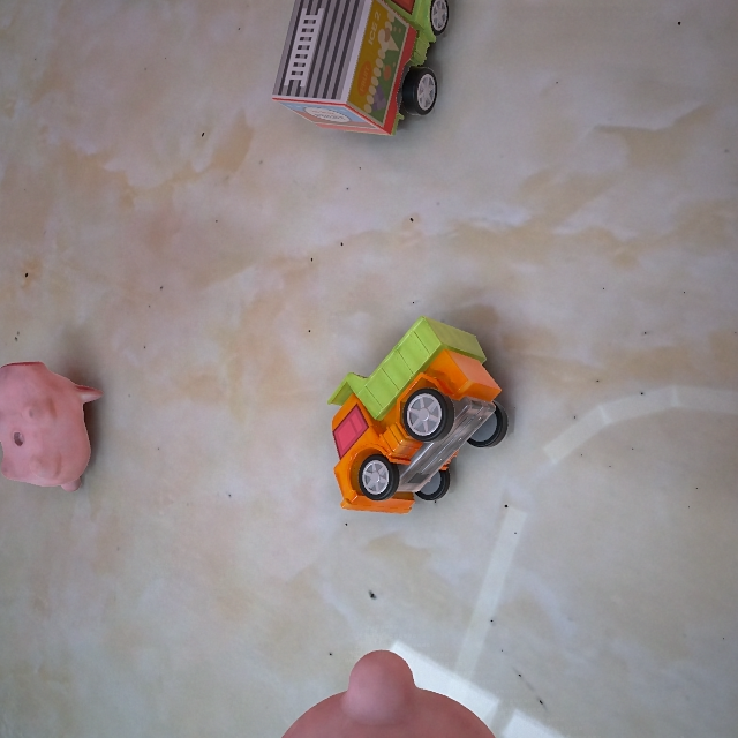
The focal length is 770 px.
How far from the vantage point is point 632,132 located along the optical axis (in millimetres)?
195

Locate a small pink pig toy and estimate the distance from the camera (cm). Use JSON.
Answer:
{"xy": [29, 436], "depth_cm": 27.2}

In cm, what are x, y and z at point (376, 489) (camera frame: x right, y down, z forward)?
(0.2, 3.0, 19.4)

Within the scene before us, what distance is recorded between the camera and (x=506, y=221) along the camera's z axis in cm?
21.1

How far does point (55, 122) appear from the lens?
1.042 feet

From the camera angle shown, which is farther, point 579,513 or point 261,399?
point 261,399

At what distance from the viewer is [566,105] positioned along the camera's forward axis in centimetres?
20.5

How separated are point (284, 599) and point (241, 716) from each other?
4.2cm

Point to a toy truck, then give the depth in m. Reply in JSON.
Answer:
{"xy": [329, 57], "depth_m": 0.202}

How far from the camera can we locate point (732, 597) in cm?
17.6

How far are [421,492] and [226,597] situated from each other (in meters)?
0.084

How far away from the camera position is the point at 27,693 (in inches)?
11.92

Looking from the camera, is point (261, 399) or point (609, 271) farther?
point (261, 399)

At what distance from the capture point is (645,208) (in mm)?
192

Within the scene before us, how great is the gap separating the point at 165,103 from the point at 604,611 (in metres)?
0.227

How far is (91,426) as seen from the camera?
29.4 cm

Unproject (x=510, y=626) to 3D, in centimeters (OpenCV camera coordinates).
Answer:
(3.7, 6.8, 20.3)

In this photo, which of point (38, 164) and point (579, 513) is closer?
point (579, 513)

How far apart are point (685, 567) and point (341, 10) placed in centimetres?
16.3
